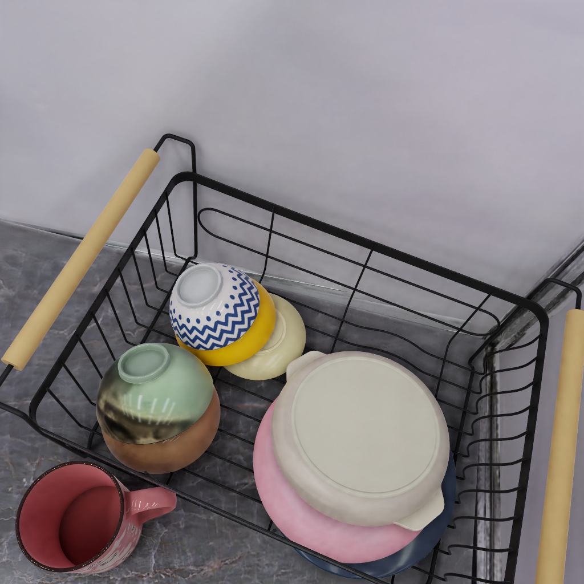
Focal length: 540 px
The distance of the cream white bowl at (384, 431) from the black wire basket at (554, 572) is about 200 millimeters.
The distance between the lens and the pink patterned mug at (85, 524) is 555 millimeters.
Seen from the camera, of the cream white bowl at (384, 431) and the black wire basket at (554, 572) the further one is the cream white bowl.
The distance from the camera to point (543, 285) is 534 millimeters.
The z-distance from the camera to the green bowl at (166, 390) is 526 millimeters.
